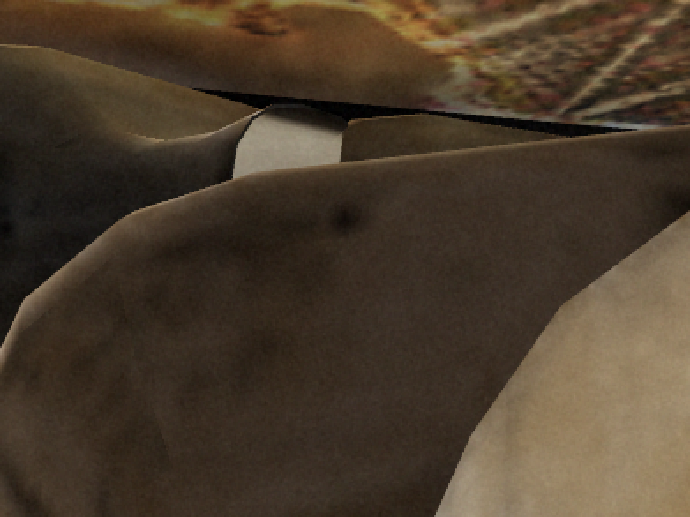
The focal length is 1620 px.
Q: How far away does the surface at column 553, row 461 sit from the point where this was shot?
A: 0.108 m
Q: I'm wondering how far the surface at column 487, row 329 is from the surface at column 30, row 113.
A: 0.081 m
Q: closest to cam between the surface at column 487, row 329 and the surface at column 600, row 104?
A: The surface at column 487, row 329
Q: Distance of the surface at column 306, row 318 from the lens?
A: 0.105 m
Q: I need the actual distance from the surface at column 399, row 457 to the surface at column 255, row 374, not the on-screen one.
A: 0.012 m
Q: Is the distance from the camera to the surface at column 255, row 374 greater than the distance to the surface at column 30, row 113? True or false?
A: False
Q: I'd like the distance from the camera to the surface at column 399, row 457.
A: 0.096 m
